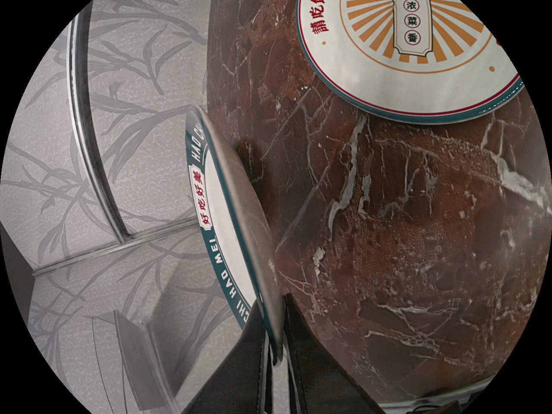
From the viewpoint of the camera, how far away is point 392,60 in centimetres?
7.6

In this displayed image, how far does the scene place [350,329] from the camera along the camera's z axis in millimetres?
194

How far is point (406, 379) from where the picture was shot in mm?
118

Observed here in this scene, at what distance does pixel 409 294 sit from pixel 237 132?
33.9cm

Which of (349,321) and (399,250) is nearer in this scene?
(399,250)

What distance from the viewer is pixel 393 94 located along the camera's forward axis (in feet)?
0.269

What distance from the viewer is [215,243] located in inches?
8.58

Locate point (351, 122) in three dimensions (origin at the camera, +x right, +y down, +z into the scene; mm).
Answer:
(58, -66, 130)

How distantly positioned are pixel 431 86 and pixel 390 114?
0.031m

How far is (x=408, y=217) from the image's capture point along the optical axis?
0.364 feet

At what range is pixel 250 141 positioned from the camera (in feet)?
0.943

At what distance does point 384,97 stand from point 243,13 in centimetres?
28.9

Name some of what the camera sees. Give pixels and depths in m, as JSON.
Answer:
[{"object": "white plate", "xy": [232, 246], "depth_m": 0.174}, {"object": "clear container", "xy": [125, 361], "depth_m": 0.179}]

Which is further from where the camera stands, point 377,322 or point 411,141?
point 377,322

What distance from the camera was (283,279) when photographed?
1.065 feet

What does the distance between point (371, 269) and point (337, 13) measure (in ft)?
0.714

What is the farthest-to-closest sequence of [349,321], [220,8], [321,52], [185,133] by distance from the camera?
[220,8], [349,321], [185,133], [321,52]

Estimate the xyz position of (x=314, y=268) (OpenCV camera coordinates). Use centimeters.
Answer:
(4.9, 7.9, 23.2)
